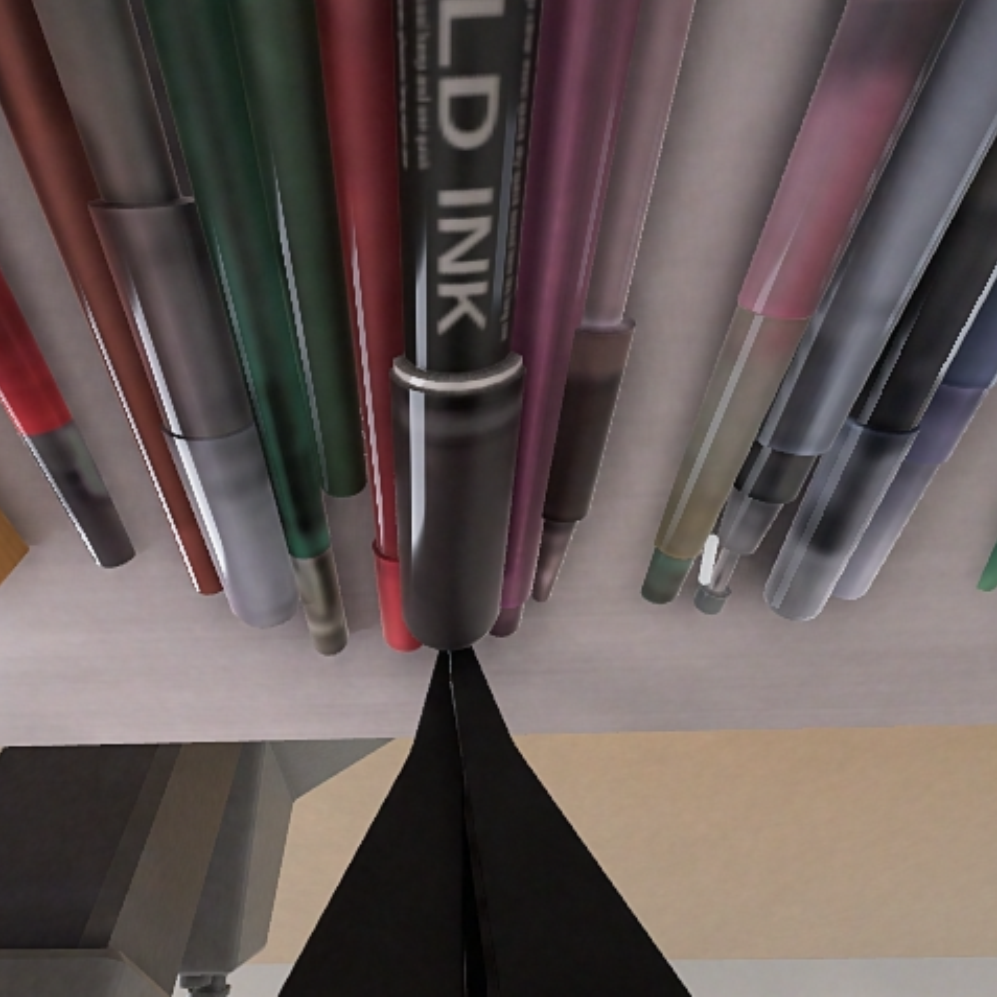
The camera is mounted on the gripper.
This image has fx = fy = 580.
The side offset from the fingertips to the point at (170, 820) works out to 7 in to the left.
Along where the gripper points, the separation between its tips and the point at (170, 820) is 3 in.
To center on the point at (7, 841), the arm must translate left.
With respect to the gripper tips, the lateral displacement of the point at (107, 914) is 7 in to the left.
